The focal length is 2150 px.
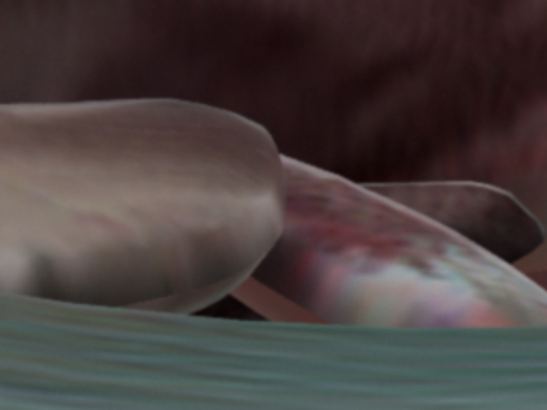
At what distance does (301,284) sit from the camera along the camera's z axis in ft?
0.723

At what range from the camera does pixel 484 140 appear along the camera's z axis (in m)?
0.298

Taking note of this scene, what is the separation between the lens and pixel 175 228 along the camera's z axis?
0.657ft

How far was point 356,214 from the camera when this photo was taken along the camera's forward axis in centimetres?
22.6

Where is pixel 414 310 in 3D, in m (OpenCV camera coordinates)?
(0.014, 0.010, 0.209)

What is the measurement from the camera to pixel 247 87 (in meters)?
0.284

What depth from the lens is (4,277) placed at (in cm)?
18.3

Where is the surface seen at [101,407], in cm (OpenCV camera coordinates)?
(-1.3, 1.6, 16.6)

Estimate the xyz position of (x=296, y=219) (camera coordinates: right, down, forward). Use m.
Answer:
(0.002, 0.002, 0.225)

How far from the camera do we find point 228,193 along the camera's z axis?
21.3 cm

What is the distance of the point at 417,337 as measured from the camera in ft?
0.599

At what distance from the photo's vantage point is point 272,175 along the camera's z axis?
0.225 m
